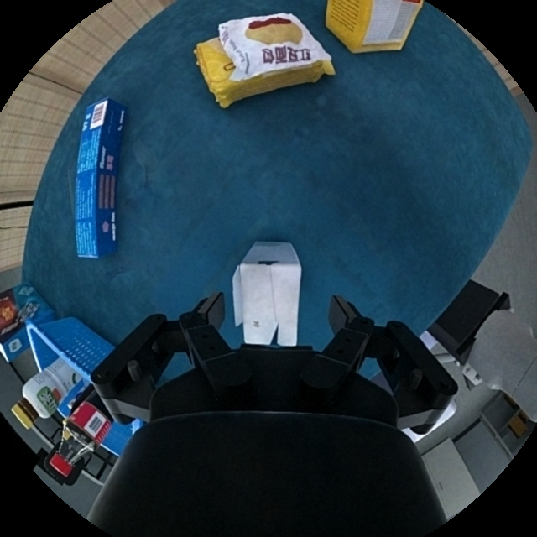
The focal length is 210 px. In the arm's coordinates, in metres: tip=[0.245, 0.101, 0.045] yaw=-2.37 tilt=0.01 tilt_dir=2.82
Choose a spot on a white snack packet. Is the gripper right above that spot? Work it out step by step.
White snack packet: pixel (268, 45)
Going straight down, the gripper lands at: (277, 268)
Gap right in the picture: about -0.011 m
Gap up in the picture: about 0.225 m
Picture right, in the arm's axes = (cos(yaw), sin(yaw)) = (cos(-2.37), sin(-2.37)) = (-0.717, -0.697)
Picture up, in the arm's axes = (-sin(yaw), cos(yaw)) = (0.697, -0.717)
Move = gap right * picture right + gap up * picture up = -0.011 * (-0.717, -0.697) + 0.225 * (0.697, -0.717) = (0.165, -0.154) m
Goal = tip + move = (0.245, 0.101) + (0.165, -0.154) = (0.410, -0.053) m
Length of the move = sqrt(0.165^2 + (-0.154)^2) = 0.226 m
Lined up (within 0.02 m)? 0.226 >= 0.02, so no
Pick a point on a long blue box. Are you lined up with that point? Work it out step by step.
Long blue box: pixel (94, 157)
Going straight down, the gripper lands at: (277, 268)
Gap right in the picture: about -0.226 m
Gap up in the picture: about 0.150 m
Picture right, in the arm's axes = (cos(yaw), sin(yaw)) = (cos(-2.37), sin(-2.37)) = (-0.717, -0.697)
Picture up, in the arm's axes = (-sin(yaw), cos(yaw)) = (0.697, -0.717)
Move = gap right * picture right + gap up * picture up = -0.226 * (-0.717, -0.697) + 0.150 * (0.697, -0.717) = (0.267, 0.050) m
Goal = tip + move = (0.245, 0.101) + (0.267, 0.050) = (0.512, 0.151) m
Length of the move = sqrt(0.267^2 + 0.050^2) = 0.272 m
Lined up (within 0.02 m)? 0.272 >= 0.02, so no
